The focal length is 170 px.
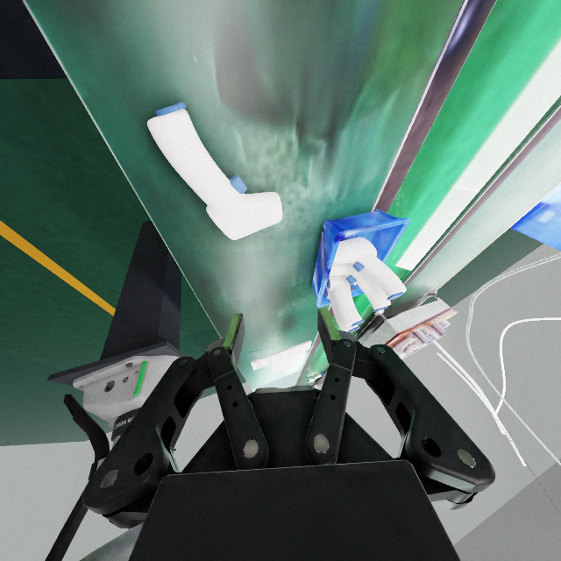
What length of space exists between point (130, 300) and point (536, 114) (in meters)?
1.07

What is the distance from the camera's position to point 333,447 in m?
0.06

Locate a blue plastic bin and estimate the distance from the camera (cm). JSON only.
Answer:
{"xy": [358, 225], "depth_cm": 28.6}

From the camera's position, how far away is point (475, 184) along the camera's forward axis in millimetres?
415

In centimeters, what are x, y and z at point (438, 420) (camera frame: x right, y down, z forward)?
(6.5, 5.7, 7.1)

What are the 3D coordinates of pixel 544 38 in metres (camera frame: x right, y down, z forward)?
(0.364, -0.334, 0.238)

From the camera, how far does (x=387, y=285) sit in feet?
0.99

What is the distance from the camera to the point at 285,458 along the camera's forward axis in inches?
2.57

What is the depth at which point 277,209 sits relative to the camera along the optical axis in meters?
0.23

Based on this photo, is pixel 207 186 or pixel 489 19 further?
pixel 489 19

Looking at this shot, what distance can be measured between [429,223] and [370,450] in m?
0.59

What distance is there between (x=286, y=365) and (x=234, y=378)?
3.158 feet

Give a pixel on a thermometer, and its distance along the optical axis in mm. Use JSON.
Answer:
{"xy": [203, 172], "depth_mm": 174}

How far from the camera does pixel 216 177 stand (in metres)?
0.18

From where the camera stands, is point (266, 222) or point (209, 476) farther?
point (266, 222)

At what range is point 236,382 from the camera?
0.285 feet

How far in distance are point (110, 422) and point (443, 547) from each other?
59.2 cm

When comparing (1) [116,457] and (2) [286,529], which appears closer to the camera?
(2) [286,529]

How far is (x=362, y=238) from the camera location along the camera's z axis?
343mm
